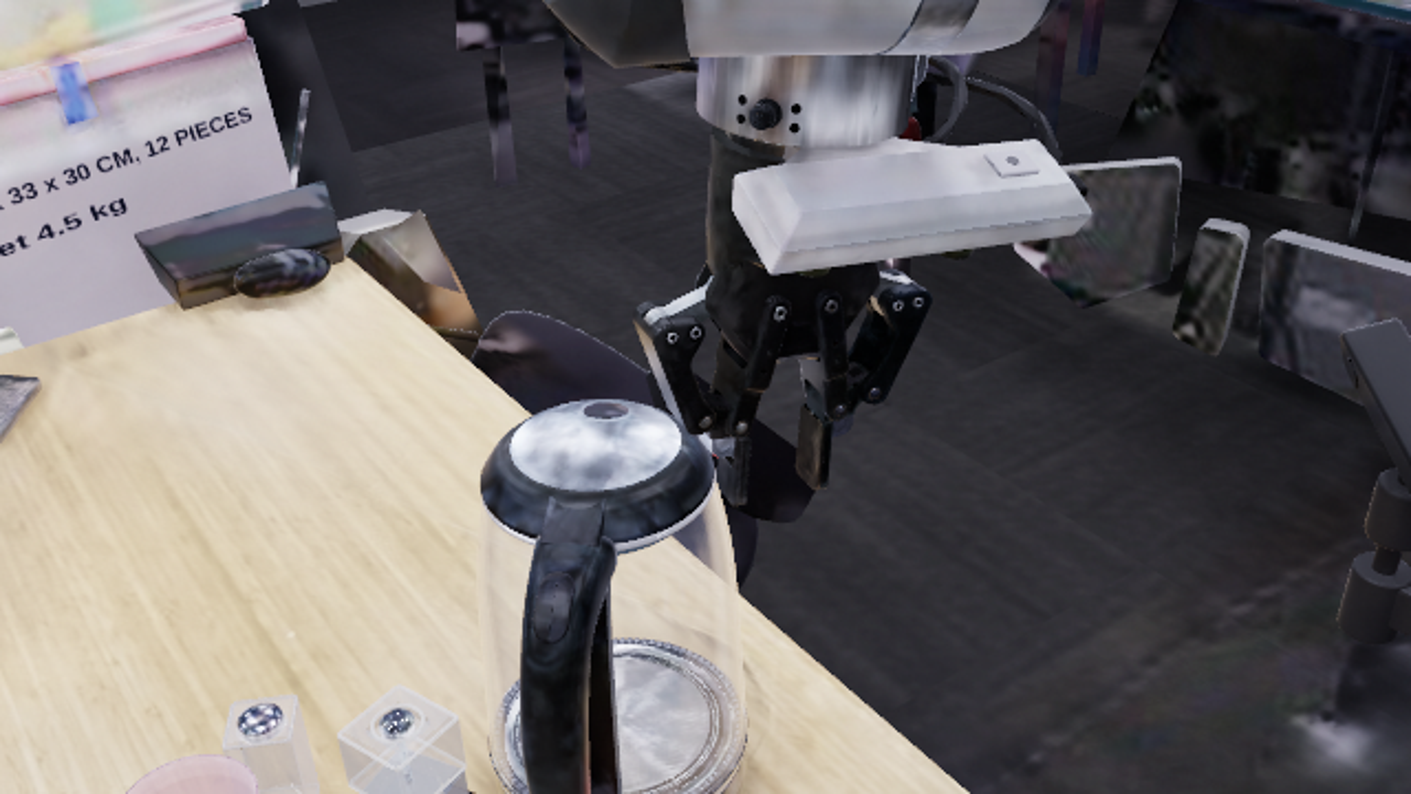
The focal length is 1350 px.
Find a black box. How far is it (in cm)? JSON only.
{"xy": [201, 250], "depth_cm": 142.6}
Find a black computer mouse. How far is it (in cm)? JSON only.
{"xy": [303, 274], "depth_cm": 140.4}
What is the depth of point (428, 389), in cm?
125.0
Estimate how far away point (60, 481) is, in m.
1.135
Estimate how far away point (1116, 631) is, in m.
2.037
